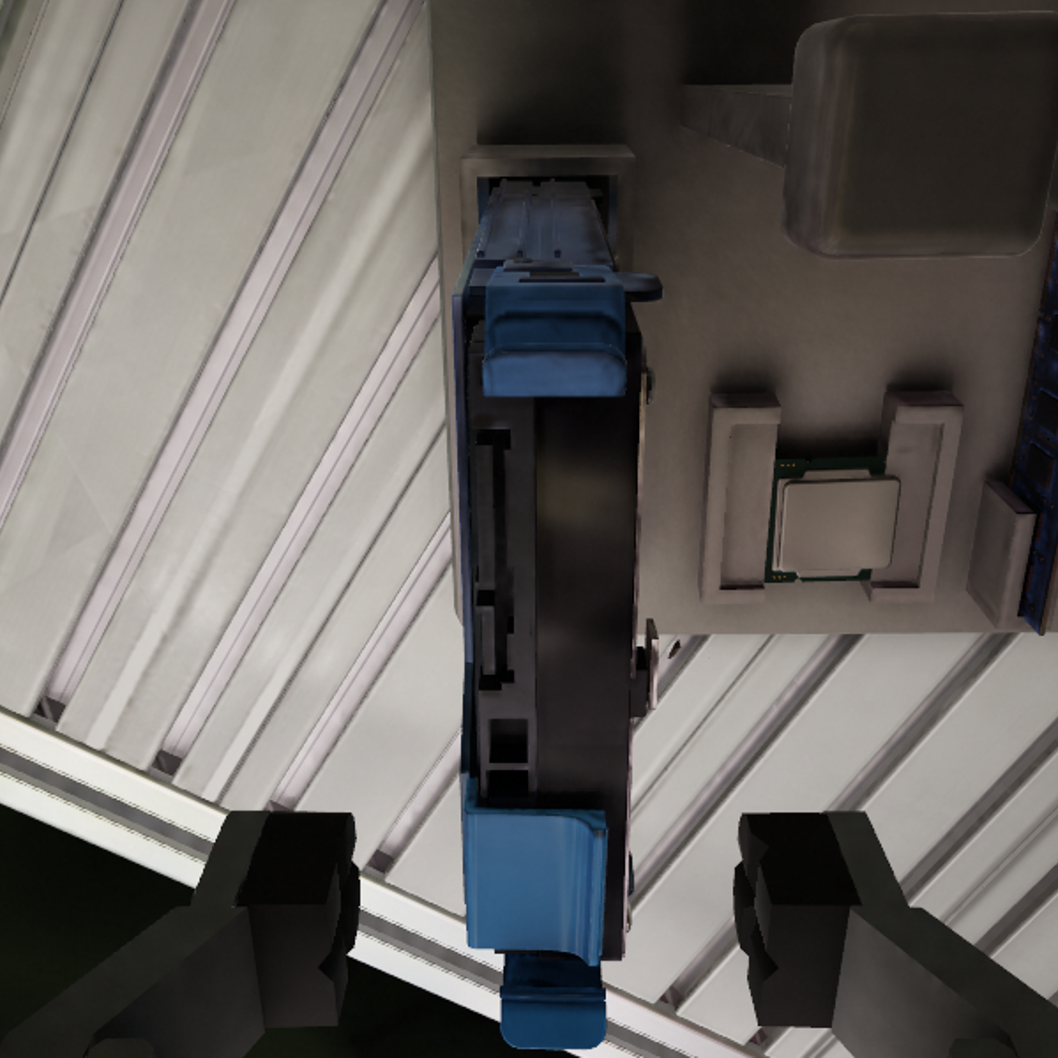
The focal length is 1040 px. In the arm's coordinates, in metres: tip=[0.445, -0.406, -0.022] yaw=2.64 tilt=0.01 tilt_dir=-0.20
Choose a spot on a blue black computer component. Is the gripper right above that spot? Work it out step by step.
Blue black computer component: pixel (557, 850)
Where the gripper would land: (546, 745)
Gap right in the picture ~ 0.002 m
Gap up in the picture ~ -0.016 m
Picture right, in the arm's axes = (cos(yaw), sin(yaw)) = (cos(2.64), sin(2.64)) = (-0.877, 0.481)
Picture up, in the arm's axes = (-sin(yaw), cos(yaw)) = (-0.481, -0.877)
Move = gap right * picture right + gap up * picture up = 0.002 * (-0.877, 0.481) + (-0.016) * (-0.481, -0.877) = (0.006, 0.015) m
New position = tip + move = (0.445, -0.406) + (0.006, 0.015) = (0.451, -0.391) m
Length of the move = sqrt(0.006**2 + 0.015**2) = 0.016 m
Lined up (within 0.02 m)? 0.016 < 0.02, so yes
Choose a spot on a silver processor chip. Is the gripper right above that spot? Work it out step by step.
Silver processor chip: pixel (825, 529)
Where the gripper would land: (546, 745)
Gap right in the picture ~ 0.076 m
Gap up in the picture ~ -0.029 m (measured parallel to the ground, though from here the point appears above the landing spot)
Picture right, in the arm's axes = (cos(yaw), sin(yaw)) = (cos(2.64), sin(2.64)) = (-0.877, 0.481)
Picture up, in the arm's axes = (-sin(yaw), cos(yaw)) = (-0.481, -0.877)
Move = gap right * picture right + gap up * picture up = 0.076 * (-0.877, 0.481) + (-0.029) * (-0.481, -0.877) = (-0.053, 0.062) m
New position = tip + move = (0.445, -0.406) + (-0.053, 0.062) = (0.392, -0.344) m
Length of the move = sqrt((-0.053)**2 + 0.062**2) = 0.082 m
Lined up (within 0.02 m)? 0.082 >= 0.02, so no
